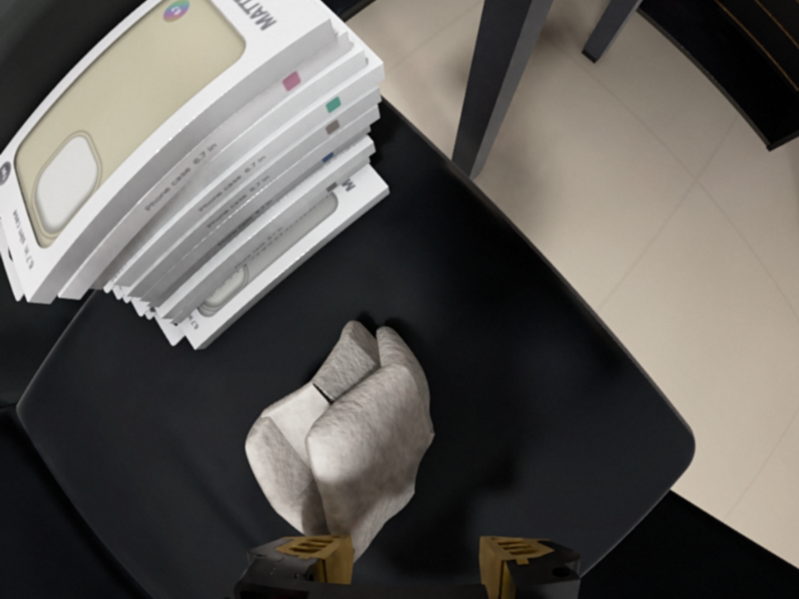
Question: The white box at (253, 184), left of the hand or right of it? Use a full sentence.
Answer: Measured against the claw, the white box at (253, 184) lies left.

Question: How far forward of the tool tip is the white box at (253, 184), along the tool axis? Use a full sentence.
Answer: The white box at (253, 184) lies ahead of the gripper tips, along the gripper axis, by 1.1 centimeters.

